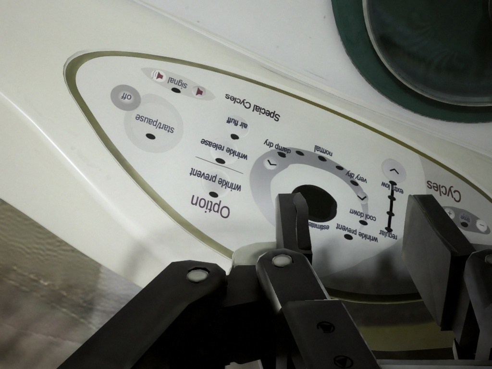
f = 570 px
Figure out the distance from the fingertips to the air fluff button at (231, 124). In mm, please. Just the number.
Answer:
224
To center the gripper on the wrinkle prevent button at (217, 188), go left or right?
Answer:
left
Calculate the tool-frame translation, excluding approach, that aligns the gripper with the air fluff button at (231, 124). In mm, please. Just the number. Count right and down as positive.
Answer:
-40, 35
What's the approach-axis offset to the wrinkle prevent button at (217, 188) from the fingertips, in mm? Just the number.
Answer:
184
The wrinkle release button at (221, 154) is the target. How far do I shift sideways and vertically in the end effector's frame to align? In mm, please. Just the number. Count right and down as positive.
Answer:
-47, 50
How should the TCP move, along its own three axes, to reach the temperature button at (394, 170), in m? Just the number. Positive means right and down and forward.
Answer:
0.080, 0.078, 0.242
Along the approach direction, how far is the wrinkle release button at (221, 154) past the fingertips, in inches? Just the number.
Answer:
7.9
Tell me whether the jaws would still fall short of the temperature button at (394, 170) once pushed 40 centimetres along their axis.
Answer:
nope
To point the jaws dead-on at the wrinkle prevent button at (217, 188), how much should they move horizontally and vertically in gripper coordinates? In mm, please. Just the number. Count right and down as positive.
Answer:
-49, 67
